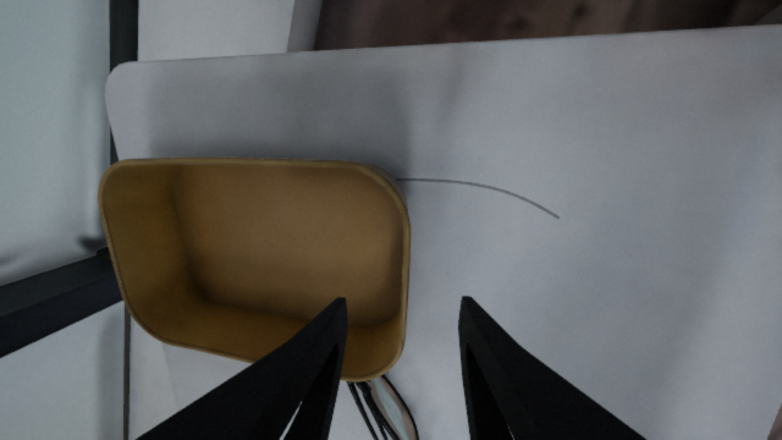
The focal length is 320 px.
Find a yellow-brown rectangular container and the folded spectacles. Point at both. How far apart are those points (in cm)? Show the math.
Yellow-brown rectangular container: at (348, 231), depth: about 18.6 cm
Folded spectacles: at (386, 406), depth: about 19.5 cm
Offset across the image: about 10.9 cm
Depth offset = 19.5 - 18.6 = 0.9 cm
Distance = sqrt(offset across the image^2 + depth offset^2) = sqrt(10.9^2 + 0.9^2) = 10.9 cm
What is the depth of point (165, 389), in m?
0.844
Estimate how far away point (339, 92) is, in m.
0.172
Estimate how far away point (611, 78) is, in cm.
14.2
